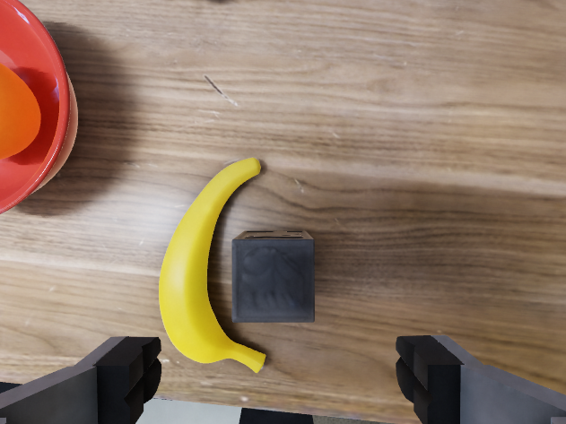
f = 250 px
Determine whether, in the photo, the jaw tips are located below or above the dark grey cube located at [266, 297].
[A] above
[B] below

B

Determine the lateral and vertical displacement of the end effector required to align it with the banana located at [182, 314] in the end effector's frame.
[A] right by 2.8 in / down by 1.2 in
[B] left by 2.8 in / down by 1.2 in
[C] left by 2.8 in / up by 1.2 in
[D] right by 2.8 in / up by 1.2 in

B

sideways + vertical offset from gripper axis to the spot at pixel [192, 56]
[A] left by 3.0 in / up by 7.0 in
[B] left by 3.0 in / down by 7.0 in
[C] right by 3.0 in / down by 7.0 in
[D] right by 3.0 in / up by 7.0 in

A

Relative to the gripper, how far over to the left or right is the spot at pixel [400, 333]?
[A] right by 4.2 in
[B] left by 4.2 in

A

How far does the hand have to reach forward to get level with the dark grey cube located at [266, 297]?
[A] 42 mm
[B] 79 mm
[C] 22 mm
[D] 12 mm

B

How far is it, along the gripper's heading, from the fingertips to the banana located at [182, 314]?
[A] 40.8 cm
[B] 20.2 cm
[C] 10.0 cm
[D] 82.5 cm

C

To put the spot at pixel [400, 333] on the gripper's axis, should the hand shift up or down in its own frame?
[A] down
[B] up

A

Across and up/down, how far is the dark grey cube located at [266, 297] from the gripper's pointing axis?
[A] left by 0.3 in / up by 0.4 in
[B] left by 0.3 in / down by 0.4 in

B

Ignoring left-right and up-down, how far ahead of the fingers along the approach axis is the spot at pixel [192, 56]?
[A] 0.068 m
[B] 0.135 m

B

